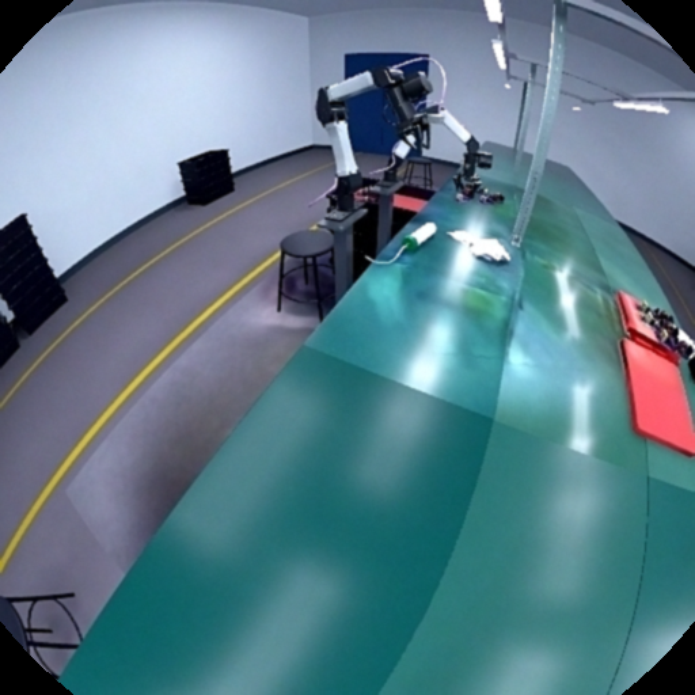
<question>Compute the norm of the vector from the red rectangular slab at x=649, y=397 to the white crumpled cloth at x=494, y=250. Roughly is fine.</question>
<answer>Best guess: 65 cm.</answer>
<question>Under 20 cm from the camera, the red rectangular slab at x=649, y=397?</question>
<answer>no</answer>
<question>Which is farther out, the spot at x=265, y=246 or the white crumpled cloth at x=494, y=250?</question>
<answer>I think the spot at x=265, y=246.</answer>
<question>Now determine: the metal post at x=532, y=196 or the spot at x=333, y=321, which is farther from the camera?</question>
<answer>The metal post at x=532, y=196.</answer>
<question>Depth to the spot at x=300, y=278, please. Roughly is fine.</question>
<answer>Somewhere near 210 cm.</answer>
<question>Does the spot at x=239, y=394 appear closer to the camera than the spot at x=483, y=242 in this picture?</question>
<answer>no</answer>
<question>how far apart the spot at x=483, y=242 and the metal post at x=532, y=196
Roughly is fine.</question>
<answer>26 cm</answer>
